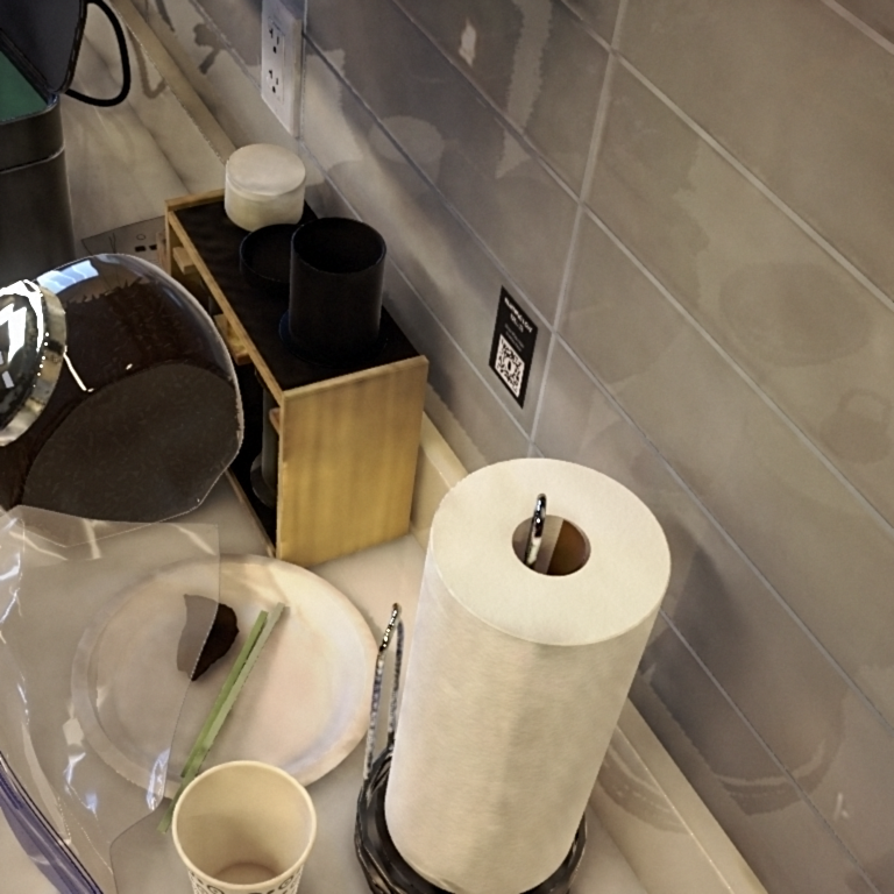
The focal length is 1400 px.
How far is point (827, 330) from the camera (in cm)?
68.6
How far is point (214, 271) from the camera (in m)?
1.113
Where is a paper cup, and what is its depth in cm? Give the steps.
Pixel: (218, 822)
Edges: (172, 827), (317, 827)
Span in pixels = 317 − 172 = 145 px
Real span ≈ 8.9 cm
Depth = focal length × real span / span in pixels = 1400 × 8.9 / 145 = 85.9 cm
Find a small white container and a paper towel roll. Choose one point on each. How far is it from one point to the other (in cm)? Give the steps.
Small white container: pixel (256, 176), depth ≈ 113.6 cm
Paper towel roll: pixel (487, 648), depth ≈ 74.2 cm
Offset across the image ≈ 37.0 cm
Depth offset = 113.6 − 74.2 = 39.4 cm
Total distance = √(offset across the image² + depth offset²) = √(37.0² + 39.4²) = 54.0 cm
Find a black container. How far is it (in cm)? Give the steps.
Pixel: (342, 260)
Edges: (333, 216), (333, 369)
Span in pixels = 369 − 216 = 153 px
Real span ≈ 11.3 cm
Depth = focal length × real span / span in pixels = 1400 × 11.3 / 153 = 103.4 cm
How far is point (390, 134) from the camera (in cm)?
106.8
